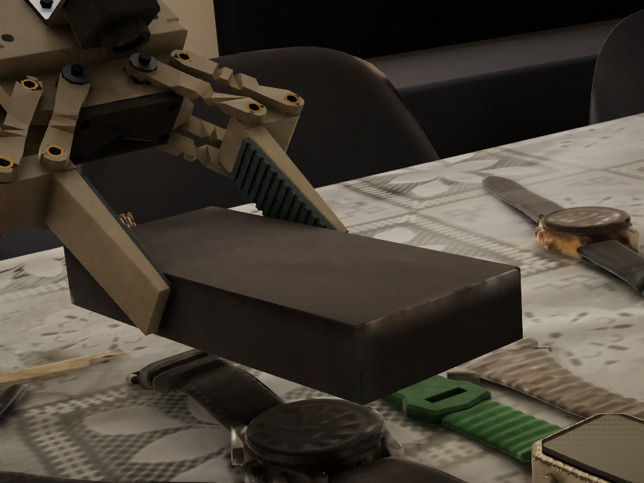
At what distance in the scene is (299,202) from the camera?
1.400ft

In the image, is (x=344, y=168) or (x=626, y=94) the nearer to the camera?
(x=344, y=168)

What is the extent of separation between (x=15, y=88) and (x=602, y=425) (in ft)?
0.731

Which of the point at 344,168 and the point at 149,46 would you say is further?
the point at 344,168

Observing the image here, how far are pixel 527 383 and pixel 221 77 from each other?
15.9 cm

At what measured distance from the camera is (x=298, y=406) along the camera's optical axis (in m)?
0.411

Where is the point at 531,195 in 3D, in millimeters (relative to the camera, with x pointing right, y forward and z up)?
(120, 694, 26)

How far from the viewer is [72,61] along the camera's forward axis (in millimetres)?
437

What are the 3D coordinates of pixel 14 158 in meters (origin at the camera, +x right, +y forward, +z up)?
(-0.098, 0.388, 0.027)

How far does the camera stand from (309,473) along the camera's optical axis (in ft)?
1.214

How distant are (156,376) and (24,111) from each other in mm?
110

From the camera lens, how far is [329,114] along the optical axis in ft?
3.335

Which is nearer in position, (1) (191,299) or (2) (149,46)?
(1) (191,299)

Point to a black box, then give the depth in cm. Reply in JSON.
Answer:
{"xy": [274, 298], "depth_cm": 34.4}

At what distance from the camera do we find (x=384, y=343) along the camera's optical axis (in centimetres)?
32.3

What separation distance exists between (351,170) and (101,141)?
1.935 ft

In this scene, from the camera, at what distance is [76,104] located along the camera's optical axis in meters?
0.417

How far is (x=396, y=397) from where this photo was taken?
0.435 m

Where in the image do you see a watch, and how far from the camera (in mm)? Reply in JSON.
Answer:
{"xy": [617, 239], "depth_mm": 592}
